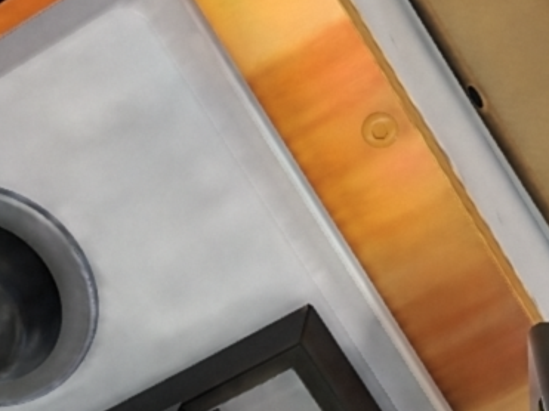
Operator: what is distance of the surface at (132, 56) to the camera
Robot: In this image, the depth of the surface at (132, 56) is roughly 9.3 inches.
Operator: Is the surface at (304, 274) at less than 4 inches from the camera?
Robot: No
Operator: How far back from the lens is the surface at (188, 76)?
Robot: From where the picture was taken, the surface at (188, 76) is about 9.3 inches away.
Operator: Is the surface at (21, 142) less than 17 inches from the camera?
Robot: Yes
